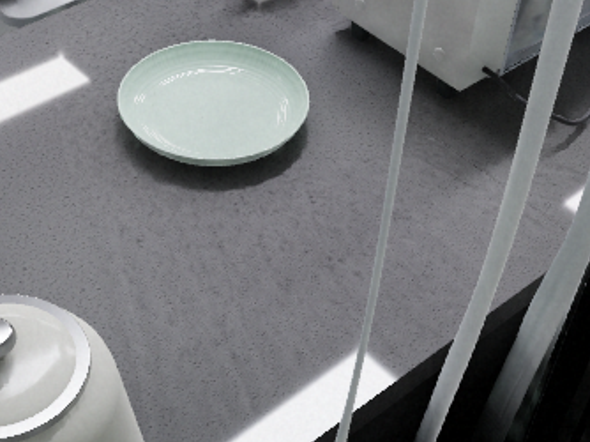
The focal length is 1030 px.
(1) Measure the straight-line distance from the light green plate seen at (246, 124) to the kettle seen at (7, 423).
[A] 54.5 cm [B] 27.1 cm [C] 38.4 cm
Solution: [A]
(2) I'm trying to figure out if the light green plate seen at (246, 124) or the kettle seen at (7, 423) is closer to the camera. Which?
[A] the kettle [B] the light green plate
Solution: [A]
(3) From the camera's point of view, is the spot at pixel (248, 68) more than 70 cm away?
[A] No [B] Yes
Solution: [B]
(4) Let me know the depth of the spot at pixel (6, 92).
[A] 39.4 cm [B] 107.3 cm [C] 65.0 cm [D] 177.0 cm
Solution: [B]
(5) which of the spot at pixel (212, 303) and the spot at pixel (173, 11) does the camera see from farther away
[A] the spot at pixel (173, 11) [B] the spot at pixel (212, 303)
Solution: [A]
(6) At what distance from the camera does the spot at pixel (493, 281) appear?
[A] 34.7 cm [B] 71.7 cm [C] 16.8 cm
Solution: [B]
